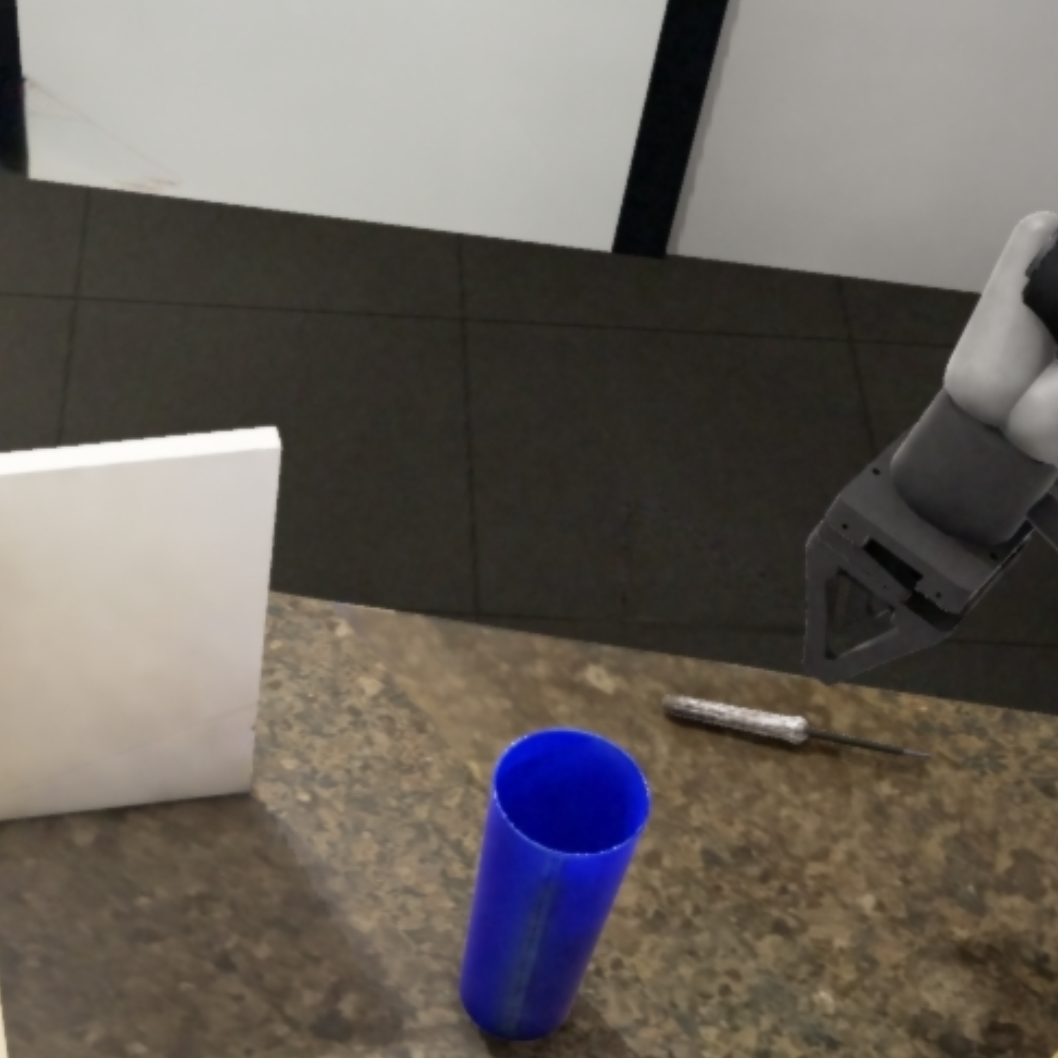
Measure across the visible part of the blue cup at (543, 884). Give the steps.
Physical size ≈ 5.8 cm
Edges: (479, 859), (609, 911)
Apparent size = √((609 - 479)² + (911 - 859)²) = 140 px
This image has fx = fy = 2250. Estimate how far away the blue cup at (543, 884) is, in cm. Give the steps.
Depth = focal length · physical size / apparent size = 2250 · 5.8 / 140 = 93.2 cm
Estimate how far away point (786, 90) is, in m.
2.561
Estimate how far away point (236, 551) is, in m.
0.966
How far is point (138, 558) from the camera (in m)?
0.958
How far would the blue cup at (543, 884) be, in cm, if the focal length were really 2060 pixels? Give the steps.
Depth = focal length · physical size / apparent size = 2060 · 5.8 / 140 = 85.3 cm
